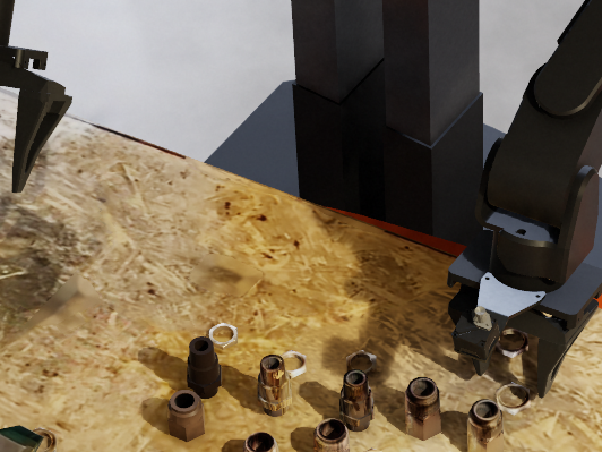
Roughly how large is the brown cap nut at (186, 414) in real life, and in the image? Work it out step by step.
Real size ≈ 3.9 cm
Edge pixels: (186, 389), (186, 441)
Apparent size = 441 - 389 = 52 px
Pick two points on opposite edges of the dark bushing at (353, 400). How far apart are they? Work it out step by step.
Real size ≈ 2.5 cm
Edge pixels: (339, 400), (373, 400)
Apparent size = 373 - 339 = 34 px
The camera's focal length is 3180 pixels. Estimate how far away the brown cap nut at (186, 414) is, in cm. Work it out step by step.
Distance = focal length × real size / apparent size = 3180 × 3.9 / 52 = 238.5 cm
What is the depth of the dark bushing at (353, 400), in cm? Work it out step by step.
Distance = focal length × real size / apparent size = 3180 × 2.5 / 34 = 233.8 cm
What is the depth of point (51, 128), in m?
2.270
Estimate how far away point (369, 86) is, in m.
2.751
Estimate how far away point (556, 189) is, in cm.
222.0
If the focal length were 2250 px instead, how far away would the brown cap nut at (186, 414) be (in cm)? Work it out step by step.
Distance = focal length × real size / apparent size = 2250 × 3.9 / 52 = 168.8 cm
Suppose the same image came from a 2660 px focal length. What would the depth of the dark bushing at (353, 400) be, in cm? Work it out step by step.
Distance = focal length × real size / apparent size = 2660 × 2.5 / 34 = 195.6 cm
